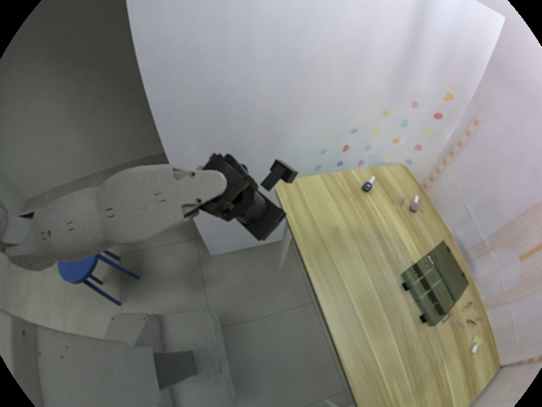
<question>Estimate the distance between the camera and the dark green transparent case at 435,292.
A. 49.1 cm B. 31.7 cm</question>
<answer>A. 49.1 cm</answer>
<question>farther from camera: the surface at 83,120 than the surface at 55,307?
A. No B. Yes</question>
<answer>B. Yes</answer>
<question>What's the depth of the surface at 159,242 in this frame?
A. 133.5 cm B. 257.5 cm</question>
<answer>A. 133.5 cm</answer>
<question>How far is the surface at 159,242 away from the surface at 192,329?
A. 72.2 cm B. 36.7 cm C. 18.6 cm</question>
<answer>A. 72.2 cm</answer>
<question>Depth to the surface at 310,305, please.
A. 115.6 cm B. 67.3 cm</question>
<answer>A. 115.6 cm</answer>
